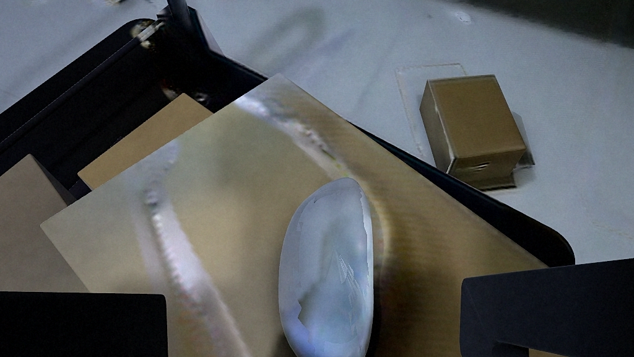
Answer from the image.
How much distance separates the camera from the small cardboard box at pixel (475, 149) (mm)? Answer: 590
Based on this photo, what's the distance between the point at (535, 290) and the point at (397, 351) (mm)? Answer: 76
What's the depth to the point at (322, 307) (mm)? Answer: 106
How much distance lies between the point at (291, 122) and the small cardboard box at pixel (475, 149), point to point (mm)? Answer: 483
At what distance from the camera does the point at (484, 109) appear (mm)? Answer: 628
